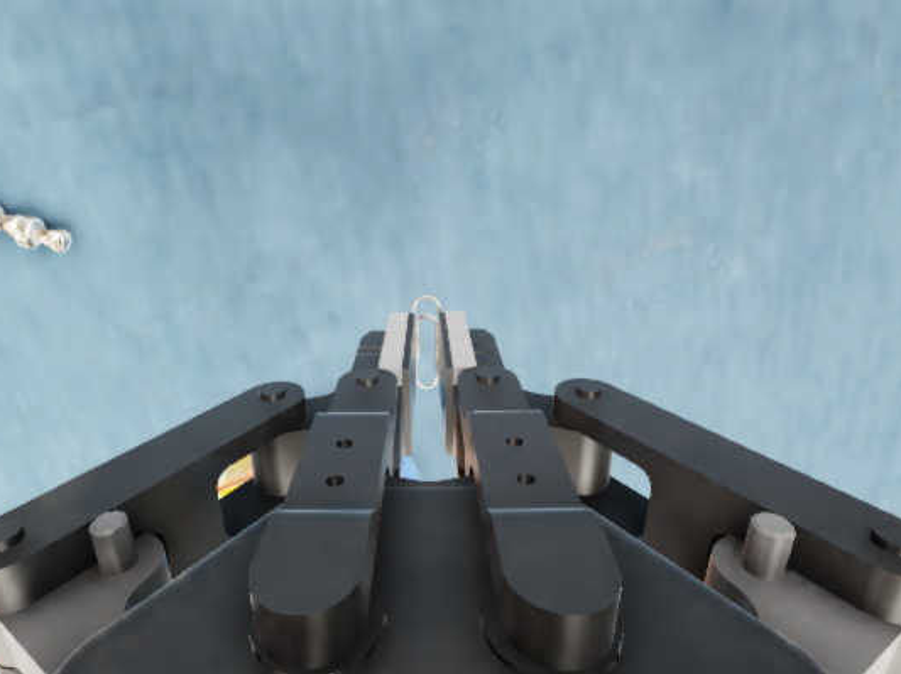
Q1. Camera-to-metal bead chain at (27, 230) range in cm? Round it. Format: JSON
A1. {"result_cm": 21}

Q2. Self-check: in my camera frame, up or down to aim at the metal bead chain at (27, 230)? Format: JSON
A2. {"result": "up"}

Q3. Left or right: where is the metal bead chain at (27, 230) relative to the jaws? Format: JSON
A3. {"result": "left"}

